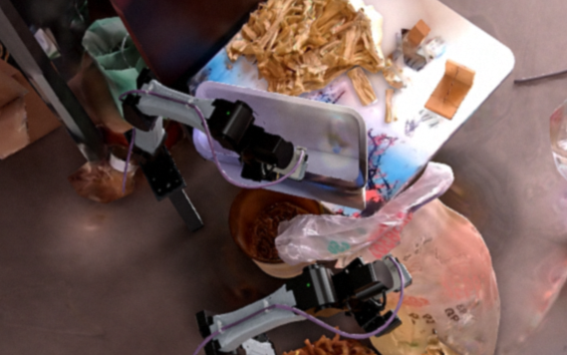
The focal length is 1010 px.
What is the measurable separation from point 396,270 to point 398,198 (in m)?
0.51

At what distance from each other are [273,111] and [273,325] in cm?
61.8

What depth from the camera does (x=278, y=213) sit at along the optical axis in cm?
284.4

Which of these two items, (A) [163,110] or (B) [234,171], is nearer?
(A) [163,110]

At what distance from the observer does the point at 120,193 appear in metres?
2.94

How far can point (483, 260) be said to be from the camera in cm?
257.3

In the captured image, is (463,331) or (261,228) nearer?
(463,331)

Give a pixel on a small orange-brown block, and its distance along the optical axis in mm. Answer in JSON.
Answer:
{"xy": [420, 32], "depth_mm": 2460}

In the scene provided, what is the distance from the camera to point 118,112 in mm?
2966

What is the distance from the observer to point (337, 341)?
2.75 meters

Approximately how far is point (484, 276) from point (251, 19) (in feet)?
2.89

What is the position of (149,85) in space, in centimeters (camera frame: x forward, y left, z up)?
(204.0, 27.0, 18.7)

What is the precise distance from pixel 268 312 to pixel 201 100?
18.26 inches

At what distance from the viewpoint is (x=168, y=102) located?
2007 millimetres

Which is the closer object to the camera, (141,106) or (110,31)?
(141,106)

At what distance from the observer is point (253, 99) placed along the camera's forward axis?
2241 millimetres

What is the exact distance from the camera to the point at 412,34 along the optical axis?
2.49m

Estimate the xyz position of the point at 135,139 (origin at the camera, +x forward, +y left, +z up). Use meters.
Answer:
(2.323, 0.343, 0.089)
